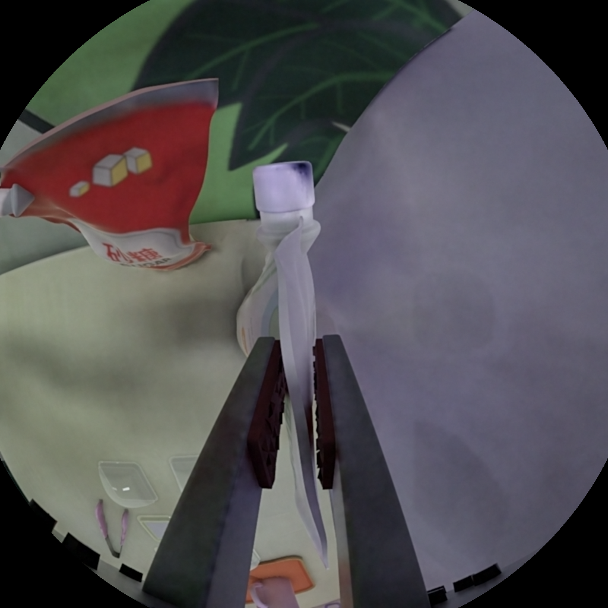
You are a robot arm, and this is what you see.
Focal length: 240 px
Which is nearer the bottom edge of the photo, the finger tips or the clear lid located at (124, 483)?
the clear lid located at (124, 483)
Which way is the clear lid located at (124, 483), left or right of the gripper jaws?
left
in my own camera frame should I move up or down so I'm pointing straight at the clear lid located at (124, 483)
down
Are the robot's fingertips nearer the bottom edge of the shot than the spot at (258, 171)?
yes
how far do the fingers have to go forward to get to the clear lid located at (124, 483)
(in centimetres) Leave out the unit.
2.7
